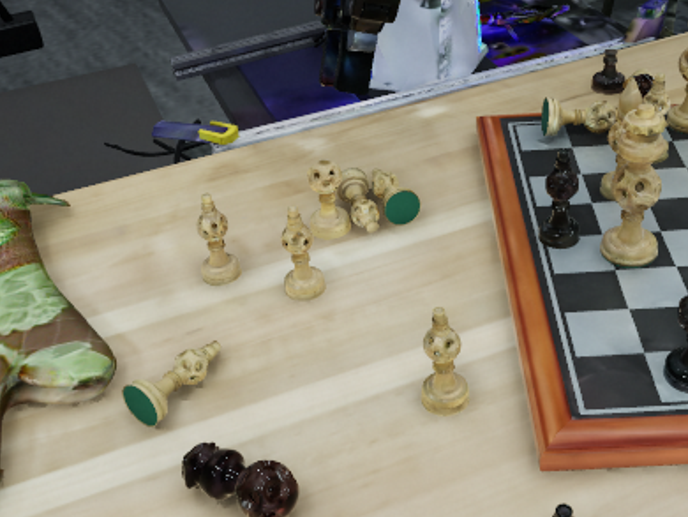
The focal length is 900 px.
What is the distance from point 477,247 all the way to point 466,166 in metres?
0.113

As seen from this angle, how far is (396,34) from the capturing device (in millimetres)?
1043

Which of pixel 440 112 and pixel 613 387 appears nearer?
pixel 613 387

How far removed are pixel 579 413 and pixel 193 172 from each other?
416mm

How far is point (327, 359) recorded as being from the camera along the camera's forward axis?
56.7 centimetres

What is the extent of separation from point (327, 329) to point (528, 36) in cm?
76.0

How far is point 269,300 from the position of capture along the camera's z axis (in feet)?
2.034

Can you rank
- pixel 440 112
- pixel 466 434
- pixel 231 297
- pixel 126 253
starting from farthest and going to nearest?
pixel 440 112 → pixel 126 253 → pixel 231 297 → pixel 466 434

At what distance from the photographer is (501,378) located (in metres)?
0.538

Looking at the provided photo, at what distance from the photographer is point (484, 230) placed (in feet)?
2.171

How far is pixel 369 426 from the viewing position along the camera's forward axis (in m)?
0.519

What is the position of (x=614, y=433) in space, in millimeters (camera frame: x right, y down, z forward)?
(144, 93, 472)

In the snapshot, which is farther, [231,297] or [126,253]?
[126,253]

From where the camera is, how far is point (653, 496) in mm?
459

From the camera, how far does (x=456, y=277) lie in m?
0.620

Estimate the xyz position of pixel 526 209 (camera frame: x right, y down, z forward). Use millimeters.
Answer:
(132, -36, 643)

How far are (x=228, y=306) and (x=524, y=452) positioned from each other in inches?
9.16
